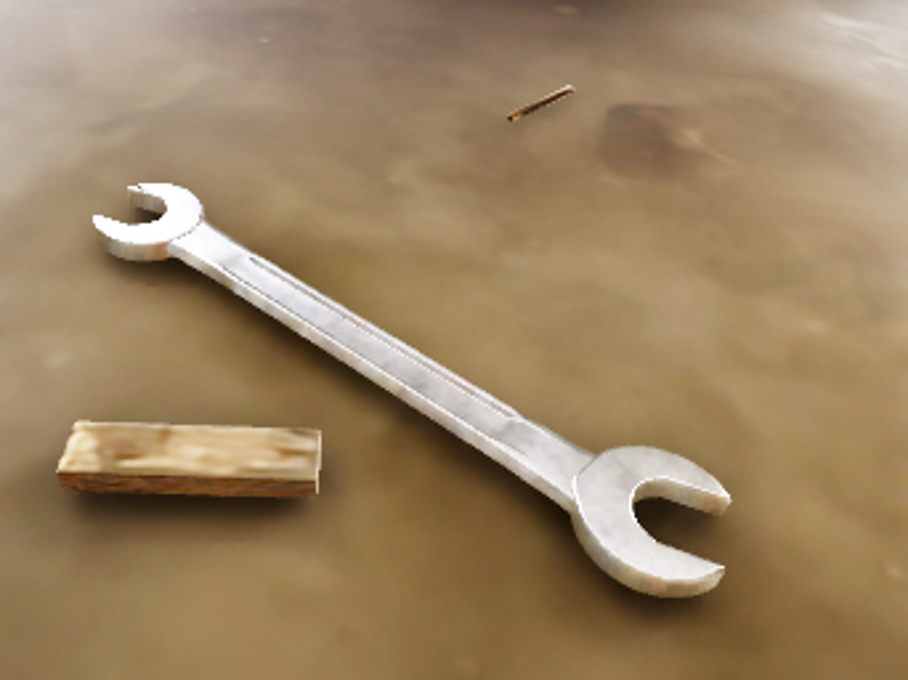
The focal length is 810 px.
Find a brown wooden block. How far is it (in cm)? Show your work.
Location: (120, 447)
Edges: (64, 455), (318, 464)
Size in pixels = √((318 - 64)² + (464 - 455)²) = 254 px
Actual size ≈ 5.7 cm
Depth = focal length · actual size / size in pixels = 810 · 5.7 / 254 = 18.2 cm
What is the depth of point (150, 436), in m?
0.187
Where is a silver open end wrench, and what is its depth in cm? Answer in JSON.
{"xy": [468, 410], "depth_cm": 20.1}
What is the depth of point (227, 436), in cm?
18.8
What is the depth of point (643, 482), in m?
0.185
